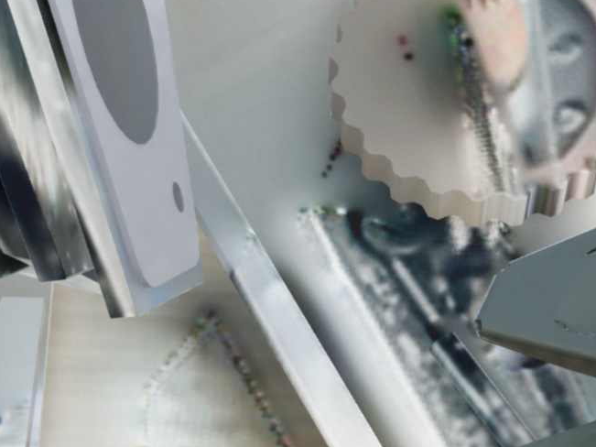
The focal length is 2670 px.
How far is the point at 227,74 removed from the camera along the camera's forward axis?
722 millimetres

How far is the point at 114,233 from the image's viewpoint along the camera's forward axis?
21.78 inches

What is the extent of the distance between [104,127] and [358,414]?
10.9cm

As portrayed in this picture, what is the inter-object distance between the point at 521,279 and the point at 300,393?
234mm

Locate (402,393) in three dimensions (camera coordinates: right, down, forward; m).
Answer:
(0.026, 0.043, 0.676)

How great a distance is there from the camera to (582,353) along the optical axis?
387 mm

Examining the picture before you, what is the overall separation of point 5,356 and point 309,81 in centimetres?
11.8

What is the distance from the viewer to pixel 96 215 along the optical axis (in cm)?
55.0

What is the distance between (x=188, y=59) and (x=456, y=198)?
0.082 metres

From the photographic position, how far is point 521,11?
2.359ft

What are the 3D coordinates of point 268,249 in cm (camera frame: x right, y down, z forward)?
(-0.8, 0.7, 69.5)

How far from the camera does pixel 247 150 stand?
711mm

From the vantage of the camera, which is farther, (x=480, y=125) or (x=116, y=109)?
(x=480, y=125)

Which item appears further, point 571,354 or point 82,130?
point 82,130

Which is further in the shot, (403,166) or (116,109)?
(403,166)

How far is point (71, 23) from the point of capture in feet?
1.794

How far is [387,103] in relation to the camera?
0.704 meters

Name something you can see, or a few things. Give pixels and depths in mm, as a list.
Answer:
- dark metal rod (474,376): 669 mm
